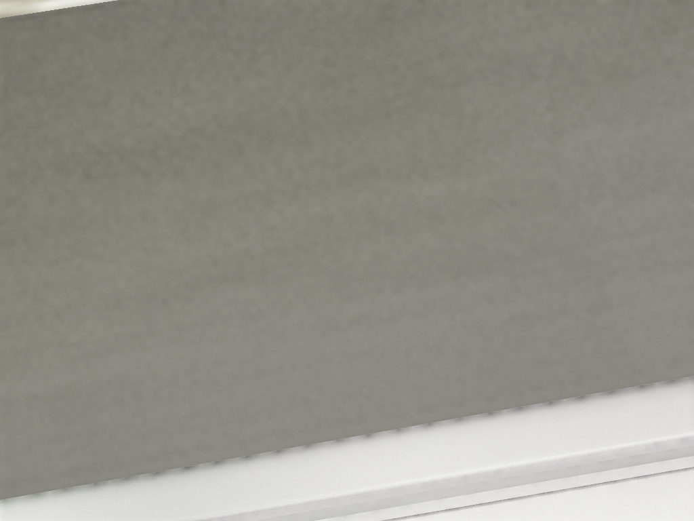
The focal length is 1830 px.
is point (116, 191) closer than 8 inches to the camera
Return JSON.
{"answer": false}
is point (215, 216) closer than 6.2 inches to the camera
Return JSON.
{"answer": false}
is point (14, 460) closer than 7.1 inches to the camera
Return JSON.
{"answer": false}
